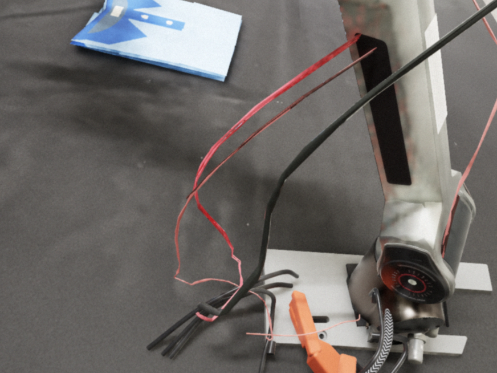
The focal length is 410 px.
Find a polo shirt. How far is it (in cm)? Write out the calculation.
Location: (182, 39)
Endpoints: (93, 13), (234, 48)
Apparent size = √((234 − 93)² + (48 − 13)²) = 145 px
Real size ≈ 21.7 cm
Depth = focal length × real size ÷ apparent size = 410 × 21.7 ÷ 145 = 61.4 cm
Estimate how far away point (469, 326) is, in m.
0.463
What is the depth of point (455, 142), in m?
0.650
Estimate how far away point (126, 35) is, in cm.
59.1
